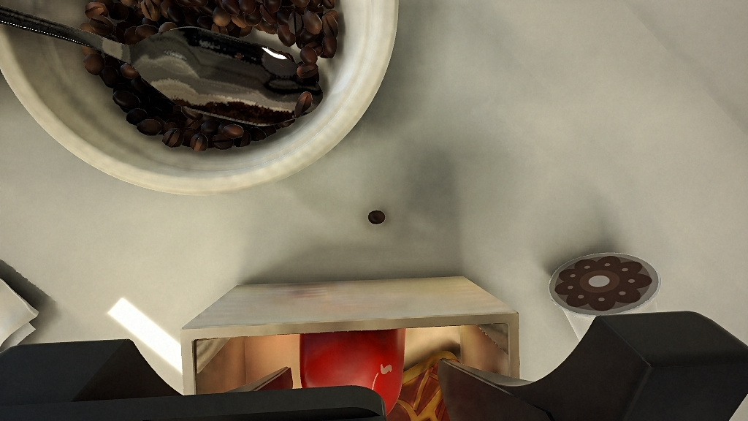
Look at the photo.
**Question:** my fingertips and the coffee bean at pixel [148, 25]: how far apart (cm)? Number only.
**Answer:** 18.9

**Question:** I need to center on the spoon at pixel [201, 78]. Shift left or right?
**Answer:** left

**Question:** In the tool frame, what is the left/right and up/down move toward the surface at [559, 31] (cm)? Number only. Use signs: + is right and down.
**Answer:** 12.0, -14.8

**Question:** State whether the surface at [133, 205] appears left or right of the gripper.
**Answer:** left

**Question:** Determine if the end effector, advanced 4 centimetres along its pointing direction, would still be short of the spoon at pixel [201, 78].
**Answer:** Yes.

**Question:** Current distance from fingertips to the surface at [316, 103] (cm)? Number only.
**Answer:** 13.4

**Question:** In its own camera frame, must the tool tip rise or drop to point straight at the spoon at pixel [201, 78]?
**Answer:** up

